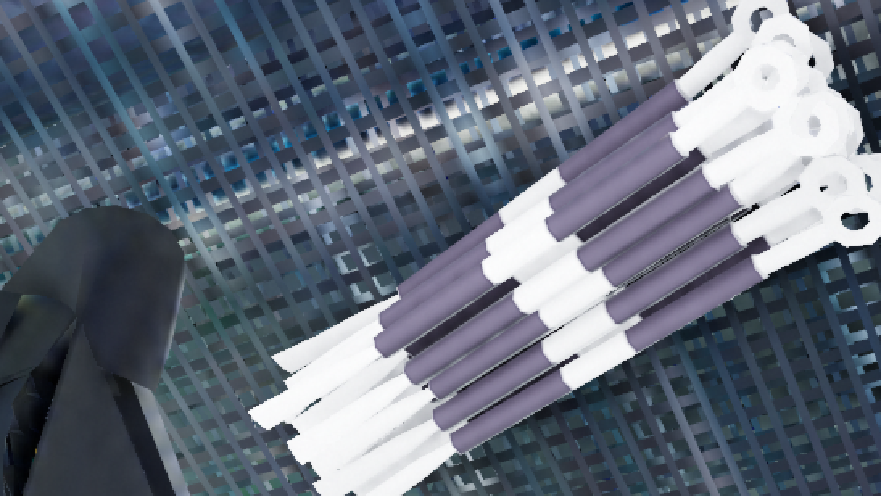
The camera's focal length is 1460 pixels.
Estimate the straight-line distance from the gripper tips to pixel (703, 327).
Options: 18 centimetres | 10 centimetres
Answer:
10 centimetres
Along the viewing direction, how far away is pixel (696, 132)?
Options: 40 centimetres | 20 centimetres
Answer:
20 centimetres
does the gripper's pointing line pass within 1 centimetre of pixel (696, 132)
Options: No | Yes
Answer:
No
